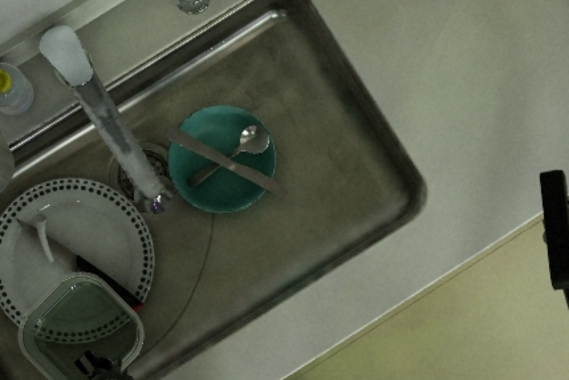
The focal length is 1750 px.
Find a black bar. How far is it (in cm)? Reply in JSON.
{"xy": [559, 255], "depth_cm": 227.4}
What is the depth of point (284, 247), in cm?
282.5
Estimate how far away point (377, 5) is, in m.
2.71
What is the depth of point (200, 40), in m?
2.74
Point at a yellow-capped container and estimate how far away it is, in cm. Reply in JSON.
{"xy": [19, 98], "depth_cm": 253.0}
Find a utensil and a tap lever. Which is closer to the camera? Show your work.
Utensil: pixel (251, 136), depth: about 277.5 cm
Tap lever: pixel (72, 57), depth: about 247.1 cm
Compare the depths: 247.1 < 277.5
Closer to the camera: tap lever
